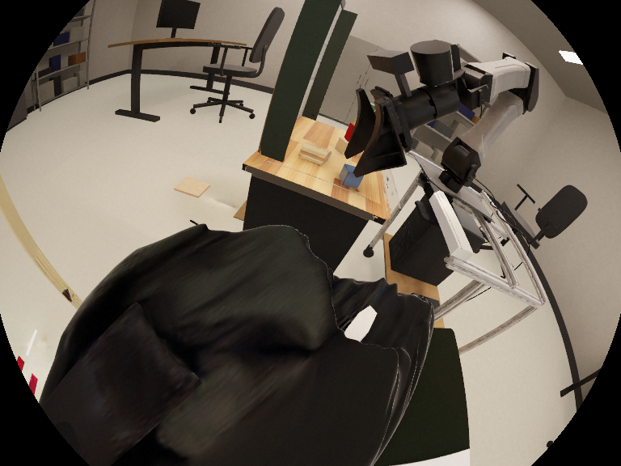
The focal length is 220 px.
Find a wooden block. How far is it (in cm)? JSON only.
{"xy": [316, 157], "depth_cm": 38.5}
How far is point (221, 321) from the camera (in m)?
0.161
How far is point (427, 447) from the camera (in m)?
0.143
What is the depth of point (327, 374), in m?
0.142
